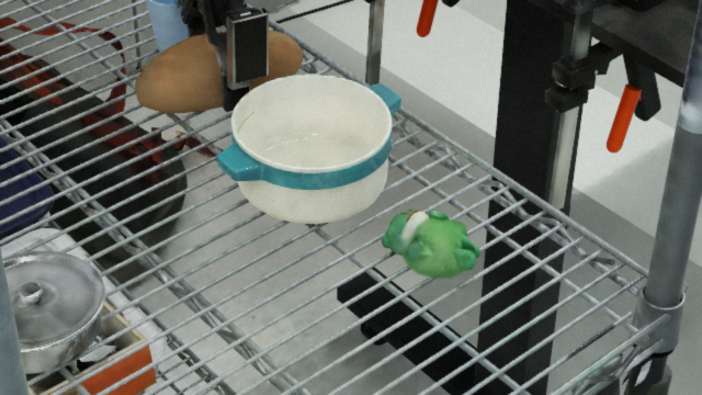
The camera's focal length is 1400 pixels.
Question: Of the white pot @ [328, 121] and the point at [621, 136], which has the smaller depth?
[A] the point at [621, 136] [B] the white pot @ [328, 121]
Answer: [B]

Question: Please tell me whether the small steel saucepan @ [32, 362] or the point at [449, 61] is farther from the camera.
[A] the point at [449, 61] [B] the small steel saucepan @ [32, 362]
Answer: [A]

Question: the depth at the small green toy @ [412, 238]?
[A] 1.87 metres [B] 1.02 metres
Answer: [B]

Question: What's the distance from my viewpoint to the point at [646, 246]?
[A] 4.60 metres [B] 9.78 metres [C] 2.17 metres [D] 1.02 metres
Answer: [C]

Question: What's the front-to-back distance from the point at [121, 142] to the point at [496, 69], relative to the camera?
[A] 1.01 metres [B] 1.91 metres [C] 0.54 metres
Answer: [C]

Question: What depth would a depth sensor at the camera report for the point at [197, 148]?
[A] 1.15 metres [B] 2.10 metres [C] 0.63 metres [D] 0.34 metres
Answer: [A]

Question: Is the point at [394, 257] more distant from the camera than 1 metre?
[A] Yes [B] No
Answer: [A]

